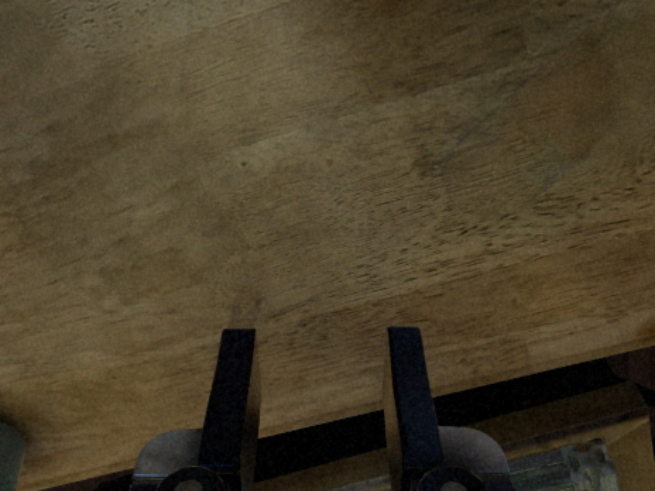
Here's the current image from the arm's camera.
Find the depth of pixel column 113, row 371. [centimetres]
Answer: Around 45.0 cm
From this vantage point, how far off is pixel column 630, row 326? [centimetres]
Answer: Around 44.4 cm
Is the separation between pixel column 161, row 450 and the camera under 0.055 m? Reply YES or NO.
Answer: NO
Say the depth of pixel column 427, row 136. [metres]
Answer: Around 0.357 m
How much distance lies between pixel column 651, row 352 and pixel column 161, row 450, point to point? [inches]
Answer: Around 73.7 in
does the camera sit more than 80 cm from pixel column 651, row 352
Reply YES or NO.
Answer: YES
